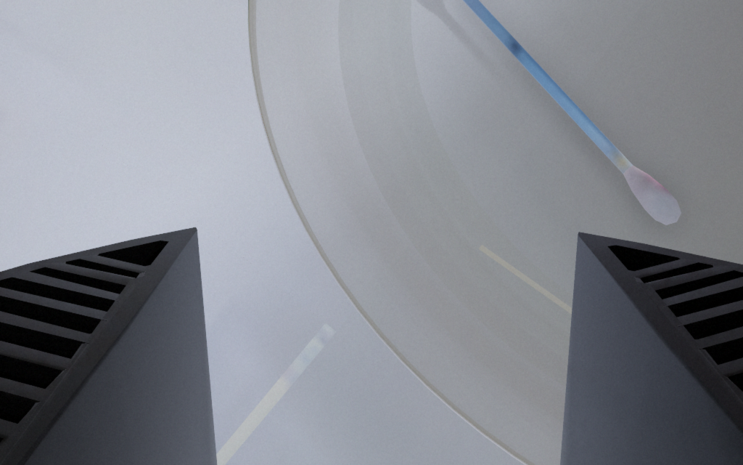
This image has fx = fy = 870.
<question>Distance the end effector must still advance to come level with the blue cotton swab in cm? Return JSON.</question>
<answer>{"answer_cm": 9.8}</answer>
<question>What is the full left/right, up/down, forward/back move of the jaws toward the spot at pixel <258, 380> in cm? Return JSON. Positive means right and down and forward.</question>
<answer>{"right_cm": -2.3, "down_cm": 4.7, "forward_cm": 8.5}</answer>
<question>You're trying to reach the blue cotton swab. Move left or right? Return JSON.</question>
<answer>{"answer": "right"}</answer>
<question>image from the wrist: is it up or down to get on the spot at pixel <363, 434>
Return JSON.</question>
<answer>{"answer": "down"}</answer>
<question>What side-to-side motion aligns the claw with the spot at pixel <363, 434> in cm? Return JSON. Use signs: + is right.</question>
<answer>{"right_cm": -0.3}</answer>
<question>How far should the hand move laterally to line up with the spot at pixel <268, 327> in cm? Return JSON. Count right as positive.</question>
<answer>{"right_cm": -2.2}</answer>
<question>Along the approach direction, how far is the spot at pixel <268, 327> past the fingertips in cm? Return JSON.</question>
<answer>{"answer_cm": 9.2}</answer>
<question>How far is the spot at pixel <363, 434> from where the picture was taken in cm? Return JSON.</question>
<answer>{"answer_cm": 16.5}</answer>
